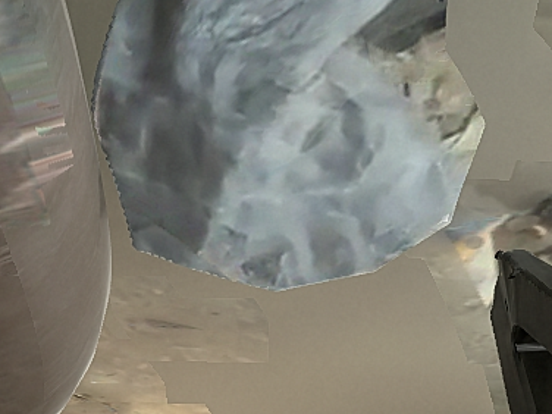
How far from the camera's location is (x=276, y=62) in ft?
1.733

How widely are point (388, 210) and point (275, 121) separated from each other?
0.098 meters

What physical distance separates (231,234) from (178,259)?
1.55 inches

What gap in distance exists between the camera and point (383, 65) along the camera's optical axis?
554 millimetres

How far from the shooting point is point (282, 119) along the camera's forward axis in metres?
0.547

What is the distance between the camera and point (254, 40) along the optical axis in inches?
21.04

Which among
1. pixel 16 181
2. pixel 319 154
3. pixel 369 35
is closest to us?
pixel 16 181

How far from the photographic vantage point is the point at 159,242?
23.19 inches

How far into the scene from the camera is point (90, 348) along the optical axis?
636 mm

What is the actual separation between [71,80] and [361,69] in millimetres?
171

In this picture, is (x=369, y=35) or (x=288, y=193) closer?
(x=369, y=35)

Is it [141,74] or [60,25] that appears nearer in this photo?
[60,25]

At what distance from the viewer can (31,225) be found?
0.501 metres

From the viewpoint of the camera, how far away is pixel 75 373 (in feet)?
2.040

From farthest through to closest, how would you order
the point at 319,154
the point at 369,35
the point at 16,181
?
the point at 319,154 → the point at 369,35 → the point at 16,181

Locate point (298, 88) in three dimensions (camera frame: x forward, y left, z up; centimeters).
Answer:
(53.9, -1.3, 6.9)

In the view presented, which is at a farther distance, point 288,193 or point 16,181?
point 288,193

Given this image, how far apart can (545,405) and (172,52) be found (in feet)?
1.464

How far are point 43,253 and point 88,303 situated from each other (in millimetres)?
85

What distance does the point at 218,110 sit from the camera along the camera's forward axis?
1.771 ft

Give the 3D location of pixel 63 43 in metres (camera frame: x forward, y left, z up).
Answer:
(0.497, 0.116, 0.089)

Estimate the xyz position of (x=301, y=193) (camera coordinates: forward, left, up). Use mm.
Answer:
(581, -16, 9)

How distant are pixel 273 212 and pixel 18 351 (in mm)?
176
